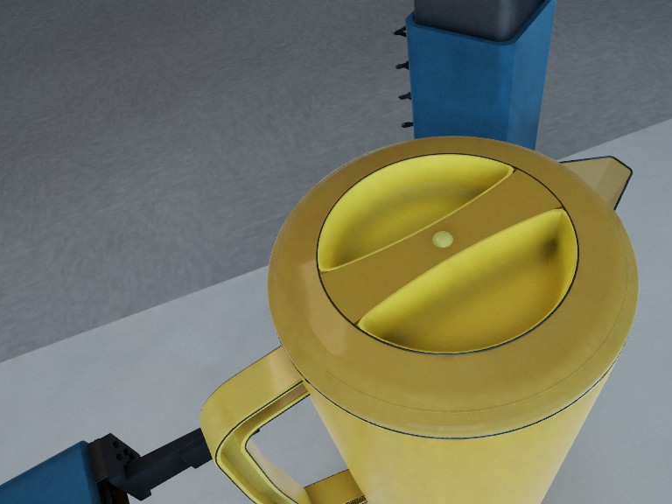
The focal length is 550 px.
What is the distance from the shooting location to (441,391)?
0.179 meters

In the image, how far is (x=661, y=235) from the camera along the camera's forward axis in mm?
518

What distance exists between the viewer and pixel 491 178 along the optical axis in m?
0.245

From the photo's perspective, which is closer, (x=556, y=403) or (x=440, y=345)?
(x=556, y=403)

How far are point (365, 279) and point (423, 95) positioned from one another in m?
0.563

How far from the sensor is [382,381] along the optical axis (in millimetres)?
185

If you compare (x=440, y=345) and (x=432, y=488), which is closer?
(x=440, y=345)

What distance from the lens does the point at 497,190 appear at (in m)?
0.227

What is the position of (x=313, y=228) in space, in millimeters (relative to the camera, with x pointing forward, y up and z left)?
(232, 10, 9)

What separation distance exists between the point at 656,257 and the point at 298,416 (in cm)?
36.1

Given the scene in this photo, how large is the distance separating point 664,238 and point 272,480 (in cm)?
44.5

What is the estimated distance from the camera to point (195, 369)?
1.688 ft

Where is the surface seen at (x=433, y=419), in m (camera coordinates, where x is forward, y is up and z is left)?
(0.178, -0.055, -0.032)

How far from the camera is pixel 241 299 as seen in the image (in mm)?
557

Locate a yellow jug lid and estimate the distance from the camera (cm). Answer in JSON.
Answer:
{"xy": [518, 285], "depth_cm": 22.0}

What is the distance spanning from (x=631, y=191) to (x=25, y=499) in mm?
570

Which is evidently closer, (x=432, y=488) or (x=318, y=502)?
(x=432, y=488)

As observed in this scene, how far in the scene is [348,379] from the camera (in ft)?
0.622
